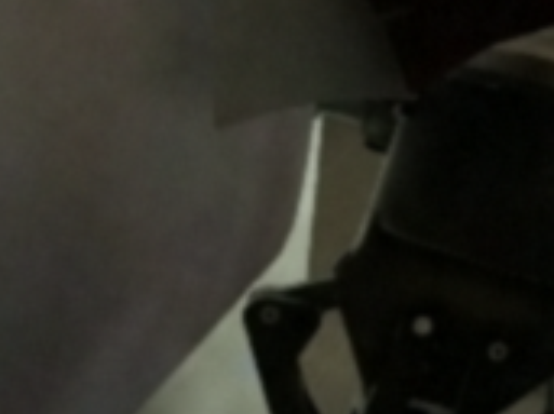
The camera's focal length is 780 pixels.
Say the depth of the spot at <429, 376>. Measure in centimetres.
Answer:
24.2
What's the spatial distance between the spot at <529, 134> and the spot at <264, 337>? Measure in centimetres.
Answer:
9.7
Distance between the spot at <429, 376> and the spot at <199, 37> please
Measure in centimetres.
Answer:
18.0
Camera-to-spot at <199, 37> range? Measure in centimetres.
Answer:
8.7
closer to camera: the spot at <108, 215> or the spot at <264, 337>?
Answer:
spot at <108, 215>
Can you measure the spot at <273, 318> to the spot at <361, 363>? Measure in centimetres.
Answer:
3.2
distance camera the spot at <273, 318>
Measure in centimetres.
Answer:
23.9
